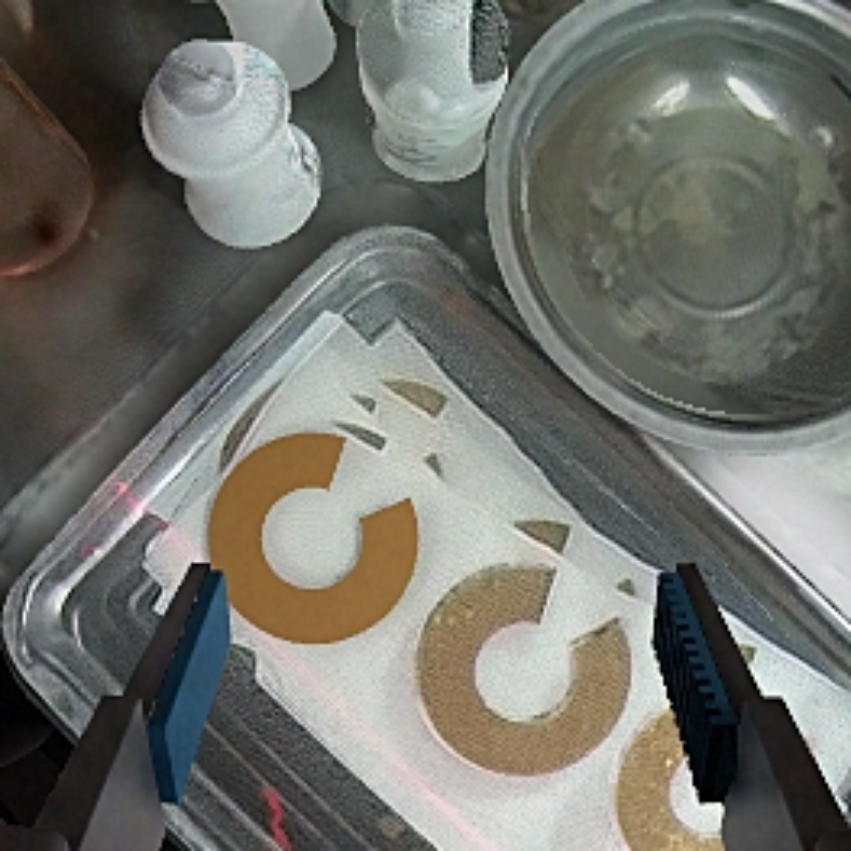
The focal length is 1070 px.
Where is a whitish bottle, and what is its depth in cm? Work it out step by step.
Pixel: (435, 131)
Edge pixels: (359, 72), (508, 72)
Size in pixels = 508 − 359 = 149 px
Physical size ≈ 5.4 cm
Depth = focal length × physical size ÷ size in pixels = 1070 × 5.4 ÷ 149 = 38.8 cm
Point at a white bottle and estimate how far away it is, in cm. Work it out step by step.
Pixel: (241, 114)
Edge pixels: (173, 171), (290, 112)
Size in pixels = √((290 − 173)² + (171 − 112)²) = 131 px
Physical size ≈ 4.7 cm
Depth = focal length × physical size ÷ size in pixels = 1070 × 4.7 ÷ 131 = 38.4 cm
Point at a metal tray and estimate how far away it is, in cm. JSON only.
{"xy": [72, 652], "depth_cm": 41.6}
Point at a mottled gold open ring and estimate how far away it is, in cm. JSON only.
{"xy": [642, 791], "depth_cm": 40.6}
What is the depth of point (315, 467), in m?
0.427
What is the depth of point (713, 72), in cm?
45.0
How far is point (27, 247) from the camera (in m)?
0.414
